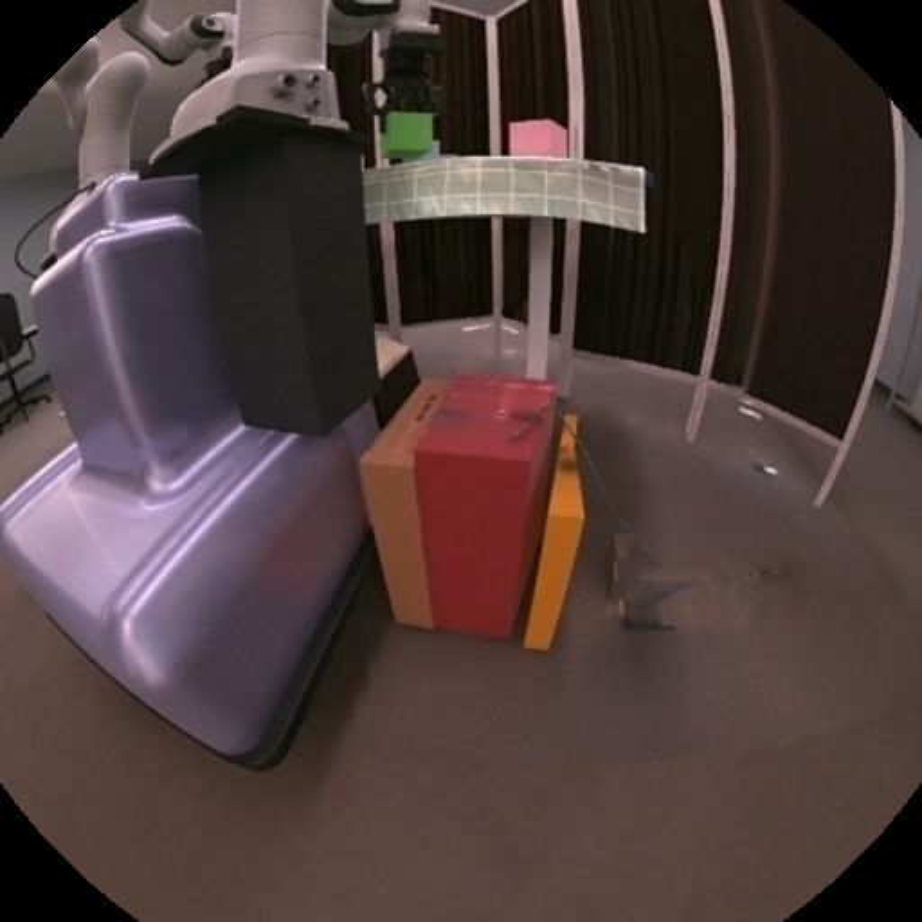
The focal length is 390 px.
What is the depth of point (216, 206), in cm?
29.6
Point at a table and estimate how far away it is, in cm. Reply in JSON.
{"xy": [407, 186], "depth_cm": 47.6}
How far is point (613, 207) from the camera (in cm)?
43.9
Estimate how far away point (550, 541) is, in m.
0.456
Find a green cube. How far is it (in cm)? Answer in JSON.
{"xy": [418, 126], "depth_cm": 45.4}
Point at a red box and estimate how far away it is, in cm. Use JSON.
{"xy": [469, 514], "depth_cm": 47.9}
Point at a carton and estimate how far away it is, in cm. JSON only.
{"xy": [386, 474], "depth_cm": 46.4}
